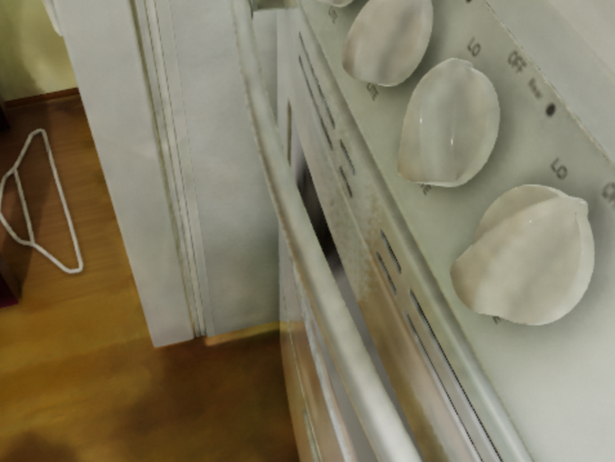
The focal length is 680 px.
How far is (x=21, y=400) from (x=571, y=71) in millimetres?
1107

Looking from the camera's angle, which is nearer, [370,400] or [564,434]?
[564,434]

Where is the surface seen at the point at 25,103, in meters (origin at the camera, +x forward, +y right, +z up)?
(1.585, -0.675, 0.304)

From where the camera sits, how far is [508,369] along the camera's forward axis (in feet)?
0.879

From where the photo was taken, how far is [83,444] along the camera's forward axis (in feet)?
3.554

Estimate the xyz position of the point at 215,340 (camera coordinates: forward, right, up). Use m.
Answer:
(1.204, -0.163, -0.194)

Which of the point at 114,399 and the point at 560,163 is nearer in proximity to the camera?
the point at 560,163

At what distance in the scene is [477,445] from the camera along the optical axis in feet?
1.085

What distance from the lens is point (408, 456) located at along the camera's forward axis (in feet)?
0.975

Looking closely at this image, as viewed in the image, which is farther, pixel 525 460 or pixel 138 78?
pixel 138 78

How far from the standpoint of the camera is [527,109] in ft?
0.885

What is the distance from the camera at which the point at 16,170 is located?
1448mm

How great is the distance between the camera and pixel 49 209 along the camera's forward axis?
1389mm

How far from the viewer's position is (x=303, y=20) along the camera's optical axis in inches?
19.28

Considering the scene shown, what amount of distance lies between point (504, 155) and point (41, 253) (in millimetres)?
1207

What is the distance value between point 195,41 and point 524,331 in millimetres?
533

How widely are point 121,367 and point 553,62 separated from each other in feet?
3.428
